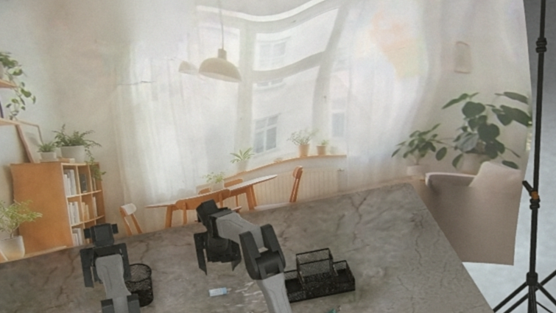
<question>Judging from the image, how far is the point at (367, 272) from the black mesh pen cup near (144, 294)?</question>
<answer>0.67m</answer>
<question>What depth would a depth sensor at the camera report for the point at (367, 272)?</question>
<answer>4.34m</answer>
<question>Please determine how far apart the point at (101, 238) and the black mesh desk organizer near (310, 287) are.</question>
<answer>0.77m</answer>
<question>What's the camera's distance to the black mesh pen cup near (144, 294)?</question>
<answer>4.23m</answer>
